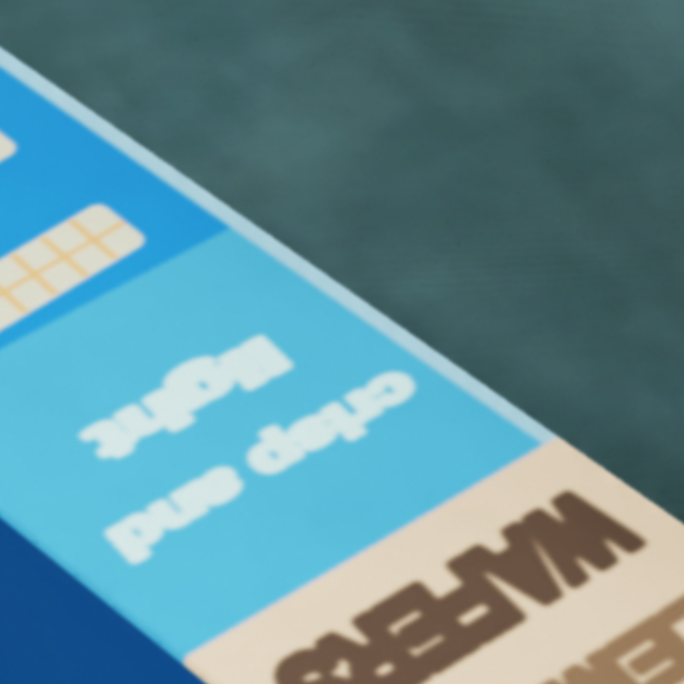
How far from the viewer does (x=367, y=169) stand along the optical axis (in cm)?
58.9

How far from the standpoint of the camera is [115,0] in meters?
0.619

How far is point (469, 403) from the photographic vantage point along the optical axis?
47.5cm

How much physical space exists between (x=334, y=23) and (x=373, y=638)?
18.3 cm

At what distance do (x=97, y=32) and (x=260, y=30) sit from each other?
22 mm

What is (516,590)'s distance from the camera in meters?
0.452

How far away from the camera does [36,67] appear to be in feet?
1.989

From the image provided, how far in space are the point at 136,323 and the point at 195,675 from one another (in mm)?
55

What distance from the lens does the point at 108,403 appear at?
47.5 centimetres

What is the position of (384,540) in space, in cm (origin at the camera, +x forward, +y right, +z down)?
(45.8, 0.4, 2.0)

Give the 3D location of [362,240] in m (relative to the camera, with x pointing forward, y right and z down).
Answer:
(0.577, 0.003, -0.013)

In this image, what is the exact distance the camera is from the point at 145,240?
1.631ft

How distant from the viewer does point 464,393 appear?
477 mm

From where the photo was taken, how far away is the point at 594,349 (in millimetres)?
560

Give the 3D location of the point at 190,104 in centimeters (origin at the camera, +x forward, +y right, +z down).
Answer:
(60.0, -2.0, -3.2)
